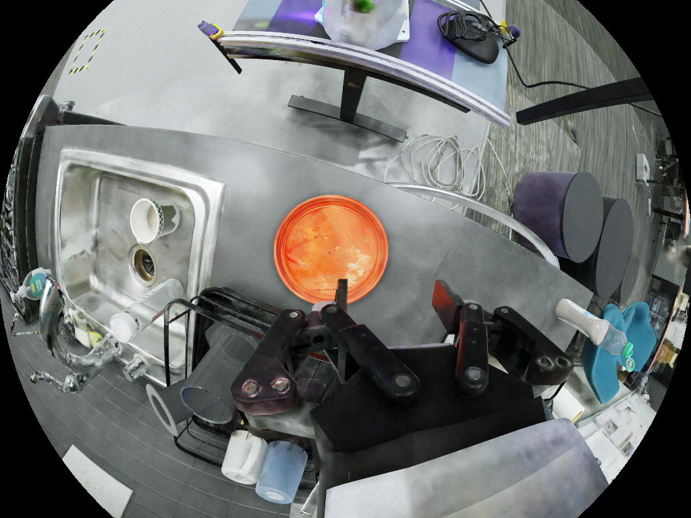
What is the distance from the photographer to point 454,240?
13.41 inches

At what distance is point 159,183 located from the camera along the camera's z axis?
28.9cm

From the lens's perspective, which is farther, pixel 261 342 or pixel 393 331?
pixel 393 331

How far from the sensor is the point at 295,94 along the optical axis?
3.275ft

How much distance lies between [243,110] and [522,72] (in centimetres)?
181.9

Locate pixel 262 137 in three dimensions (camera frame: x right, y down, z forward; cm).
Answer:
(-41.6, -61.2, 104.9)

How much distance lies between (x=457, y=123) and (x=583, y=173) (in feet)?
2.516

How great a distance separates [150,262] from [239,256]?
0.419 meters

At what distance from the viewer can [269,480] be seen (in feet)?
0.912

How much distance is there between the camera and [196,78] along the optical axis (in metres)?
0.912

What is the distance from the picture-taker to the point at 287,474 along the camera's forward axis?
11.87 inches

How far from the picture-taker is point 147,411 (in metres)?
0.355

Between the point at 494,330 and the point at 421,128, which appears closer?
the point at 494,330

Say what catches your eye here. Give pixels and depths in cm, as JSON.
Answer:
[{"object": "pouf", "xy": [540, 207], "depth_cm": 97.0}, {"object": "orange plate", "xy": [316, 242], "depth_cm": 32.6}, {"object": "faucet", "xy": [96, 361], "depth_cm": 27.9}, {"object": "black plate rack", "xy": [233, 326], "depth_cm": 22.3}, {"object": "curved silver bar", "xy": [517, 224], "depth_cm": 42.1}, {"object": "white cup", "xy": [160, 223], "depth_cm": 35.1}]

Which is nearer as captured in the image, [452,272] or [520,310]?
[452,272]

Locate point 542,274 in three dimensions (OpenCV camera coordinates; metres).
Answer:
(0.399, 0.031, 0.369)

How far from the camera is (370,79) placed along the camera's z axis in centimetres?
99.4

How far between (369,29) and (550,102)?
0.327m
